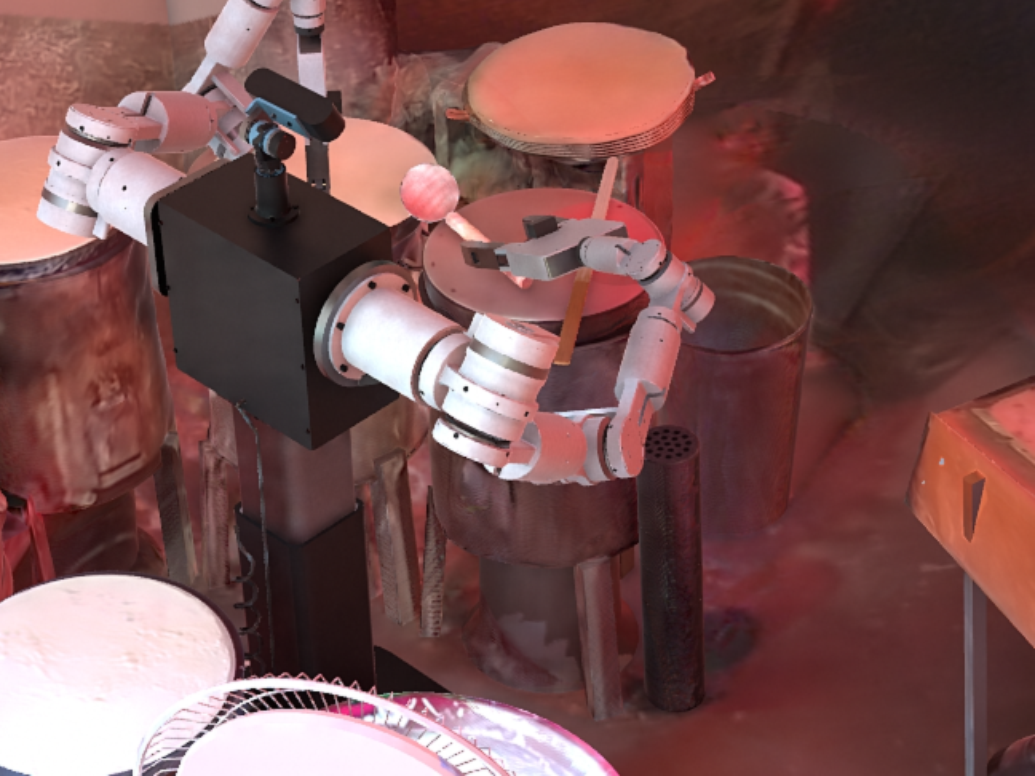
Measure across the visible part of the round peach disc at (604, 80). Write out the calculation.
True span ≈ 38.3 cm
Edges: (471, 80), (688, 80)
Apparent span = 688 − 471 = 217 px
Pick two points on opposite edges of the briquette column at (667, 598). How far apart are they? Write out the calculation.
True span ≈ 10.2 cm
Edges: (640, 599), (702, 597)
Apparent span = √((702 − 640)² + (599 − 597)²) = 62 px
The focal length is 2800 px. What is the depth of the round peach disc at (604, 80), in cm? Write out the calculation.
Distance = focal length × true span ÷ apparent span = 2800 × 38.3 ÷ 217 = 494.2 cm
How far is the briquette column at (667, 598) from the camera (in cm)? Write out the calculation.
Distance = focal length × true span ÷ apparent span = 2800 × 10.2 ÷ 62 = 460.6 cm
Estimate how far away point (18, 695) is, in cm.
366.7
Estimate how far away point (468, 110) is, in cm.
486.6
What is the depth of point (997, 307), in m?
5.657
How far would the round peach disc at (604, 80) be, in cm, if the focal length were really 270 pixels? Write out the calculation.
Distance = focal length × true span ÷ apparent span = 270 × 38.3 ÷ 217 = 47.7 cm
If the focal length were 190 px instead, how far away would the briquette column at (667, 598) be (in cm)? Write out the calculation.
Distance = focal length × true span ÷ apparent span = 190 × 10.2 ÷ 62 = 31.3 cm
